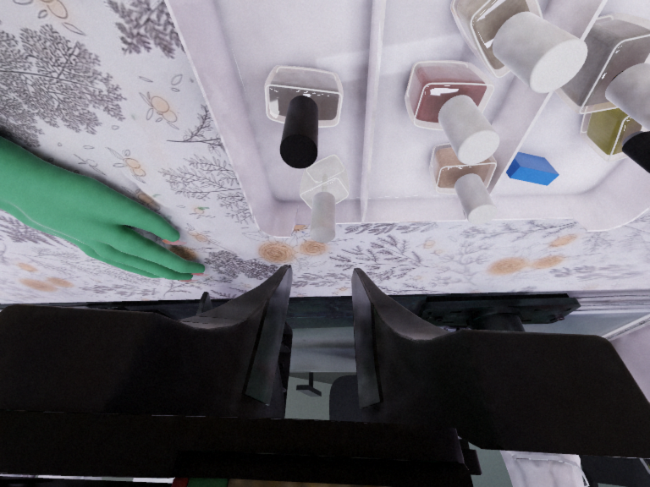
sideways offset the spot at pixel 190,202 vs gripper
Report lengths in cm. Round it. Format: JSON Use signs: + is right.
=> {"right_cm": -12}
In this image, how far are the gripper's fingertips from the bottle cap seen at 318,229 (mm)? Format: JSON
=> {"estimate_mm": 20}
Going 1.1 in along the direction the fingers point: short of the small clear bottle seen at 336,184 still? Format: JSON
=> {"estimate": true}
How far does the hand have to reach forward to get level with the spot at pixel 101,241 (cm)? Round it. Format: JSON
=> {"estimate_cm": 5}
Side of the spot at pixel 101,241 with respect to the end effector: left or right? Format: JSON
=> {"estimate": "left"}
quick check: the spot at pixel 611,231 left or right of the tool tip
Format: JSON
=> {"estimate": "right"}
